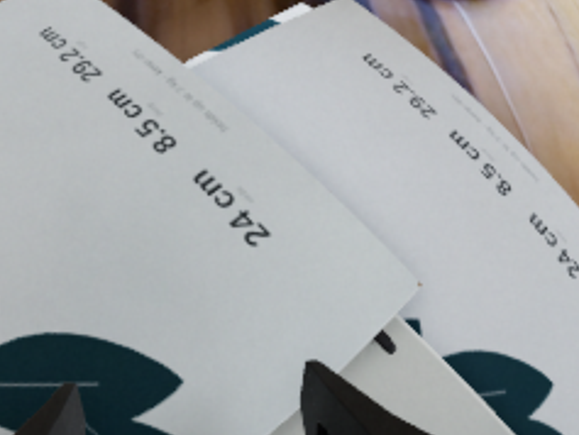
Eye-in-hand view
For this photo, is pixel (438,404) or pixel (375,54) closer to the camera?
pixel (438,404)
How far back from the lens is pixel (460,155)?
231 mm
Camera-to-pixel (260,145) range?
197 mm
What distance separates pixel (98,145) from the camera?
184 mm
